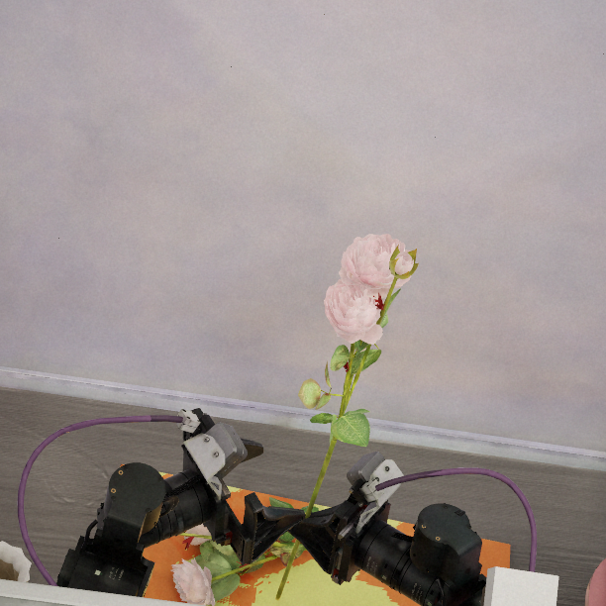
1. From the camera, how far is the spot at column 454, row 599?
Roughly 2.41 meters.
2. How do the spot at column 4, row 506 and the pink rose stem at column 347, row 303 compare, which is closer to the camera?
I'd say the pink rose stem at column 347, row 303.
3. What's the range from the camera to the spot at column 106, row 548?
It's about 2.29 meters away.
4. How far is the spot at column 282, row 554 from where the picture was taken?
Close to 2.88 meters.
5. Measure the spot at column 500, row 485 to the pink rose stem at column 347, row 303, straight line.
I get 0.87 meters.
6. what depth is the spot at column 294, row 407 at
Roughly 3.11 meters.
